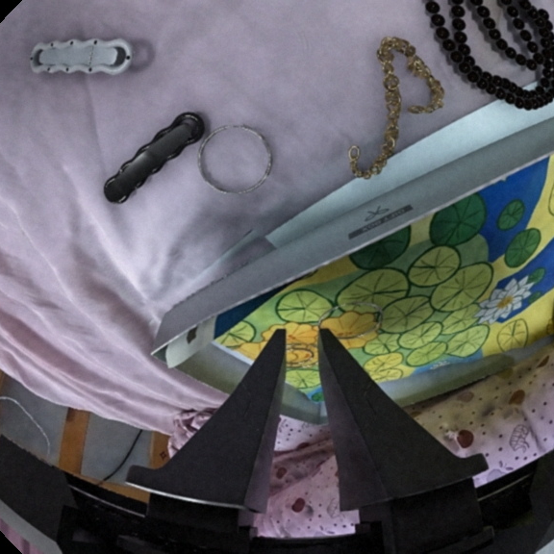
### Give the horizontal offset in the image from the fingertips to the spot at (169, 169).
Left: 6.1 centimeters.

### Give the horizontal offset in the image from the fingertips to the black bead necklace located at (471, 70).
Right: 7.1 centimeters.

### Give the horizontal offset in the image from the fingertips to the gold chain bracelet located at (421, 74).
Right: 4.8 centimeters.

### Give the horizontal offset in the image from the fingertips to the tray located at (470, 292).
Right: 13.8 centimeters.

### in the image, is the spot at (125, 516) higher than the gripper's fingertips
No.

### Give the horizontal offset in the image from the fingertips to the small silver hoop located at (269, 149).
Left: 1.4 centimeters.

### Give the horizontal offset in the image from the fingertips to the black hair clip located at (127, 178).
Left: 7.8 centimeters.

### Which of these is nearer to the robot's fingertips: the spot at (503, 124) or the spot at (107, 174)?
The spot at (107, 174).

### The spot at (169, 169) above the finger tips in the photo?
Yes.

